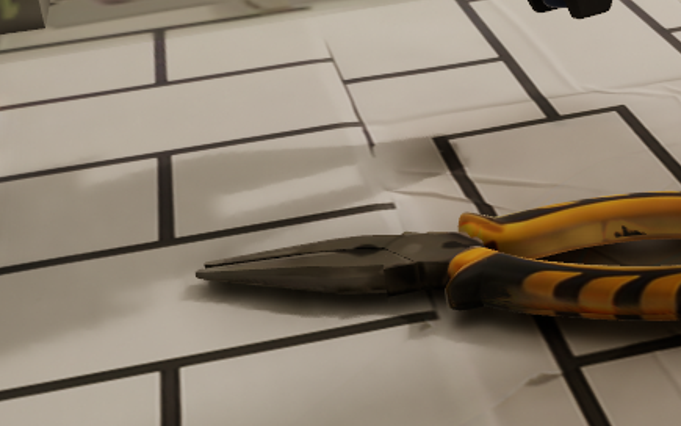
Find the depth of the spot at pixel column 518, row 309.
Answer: 33.1 centimetres
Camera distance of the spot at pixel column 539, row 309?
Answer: 32.8 centimetres
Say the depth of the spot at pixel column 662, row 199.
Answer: 35.4 centimetres
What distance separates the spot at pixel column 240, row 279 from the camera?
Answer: 36.3 centimetres
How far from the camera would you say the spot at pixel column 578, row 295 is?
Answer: 32.2 centimetres
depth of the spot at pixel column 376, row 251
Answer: 35.6 centimetres
